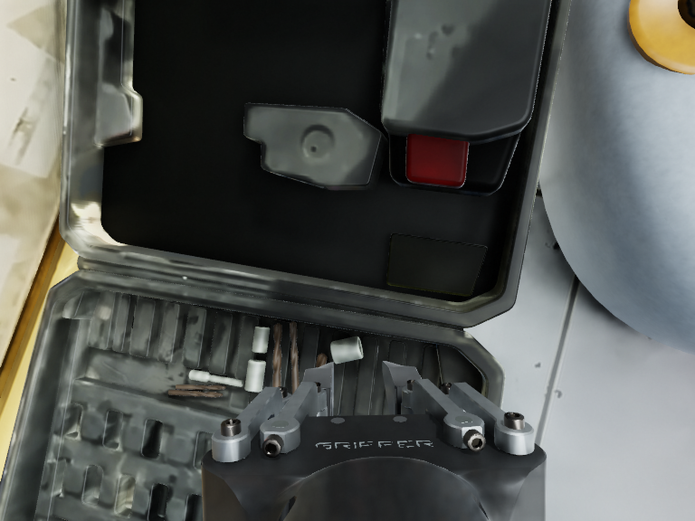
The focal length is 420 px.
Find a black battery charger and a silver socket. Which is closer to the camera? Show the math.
Black battery charger: at (472, 126), depth ≈ 20.9 cm
Silver socket: at (346, 345), depth ≈ 25.6 cm
Compare the depths: 20.9 < 25.6
Answer: black battery charger
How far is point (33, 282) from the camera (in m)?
0.32
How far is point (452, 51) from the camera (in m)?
0.21
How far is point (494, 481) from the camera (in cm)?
10.1
